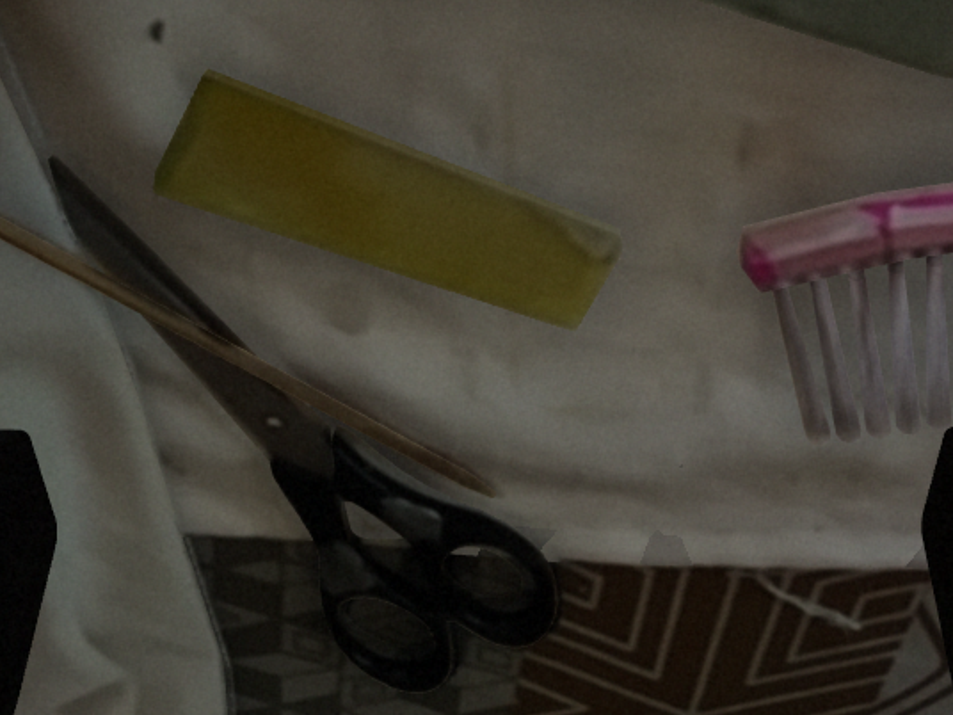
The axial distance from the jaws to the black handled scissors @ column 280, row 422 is 12.7cm.
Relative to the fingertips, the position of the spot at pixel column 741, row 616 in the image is lower.
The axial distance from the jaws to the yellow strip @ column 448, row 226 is 12.8cm.
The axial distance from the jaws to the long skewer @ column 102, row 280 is 11.8cm.
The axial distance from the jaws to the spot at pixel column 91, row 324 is 12.7cm.
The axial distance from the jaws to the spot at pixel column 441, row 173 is 12.8cm.
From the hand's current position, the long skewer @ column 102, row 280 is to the left.
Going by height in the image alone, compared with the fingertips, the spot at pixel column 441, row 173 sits higher.
